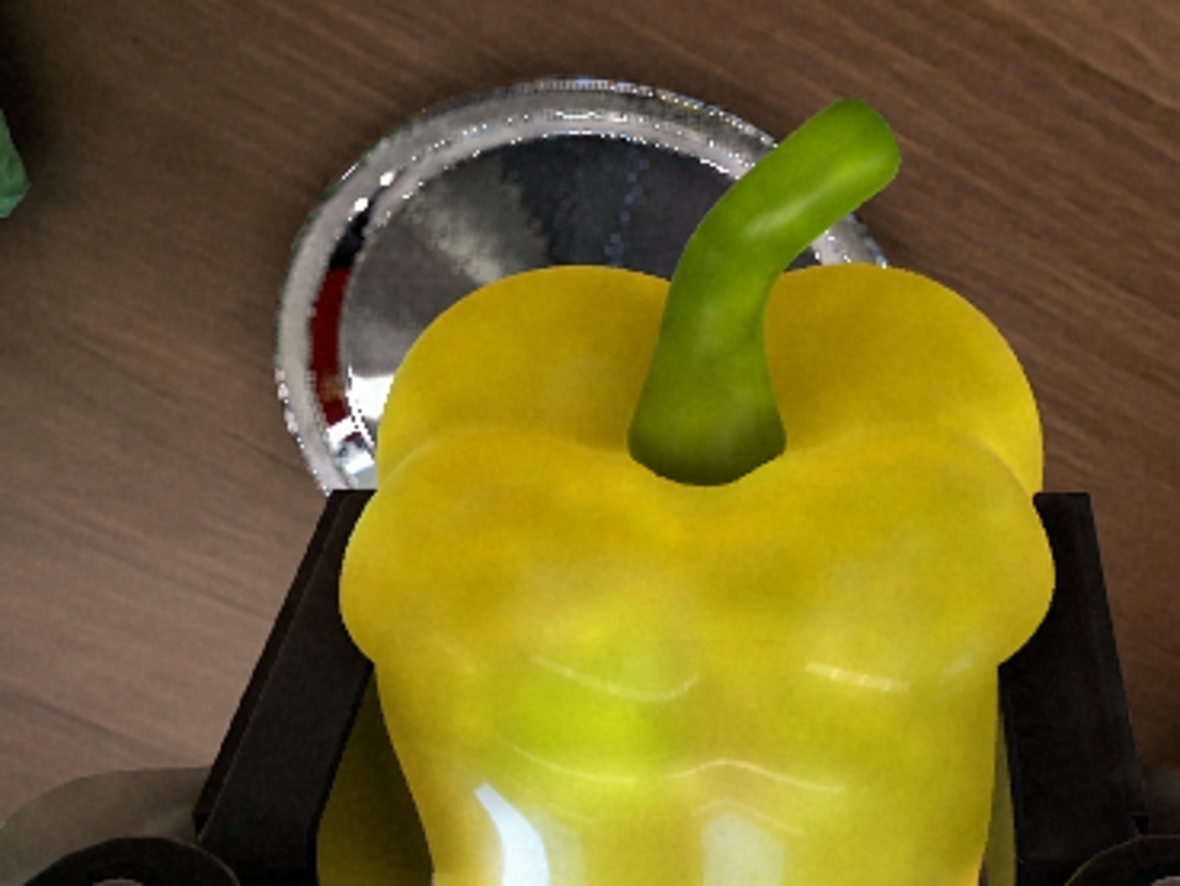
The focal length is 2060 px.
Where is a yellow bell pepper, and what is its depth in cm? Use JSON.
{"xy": [695, 689], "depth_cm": 11.7}
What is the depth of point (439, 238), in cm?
30.7
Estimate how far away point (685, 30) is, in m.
0.29
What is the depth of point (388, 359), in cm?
31.7
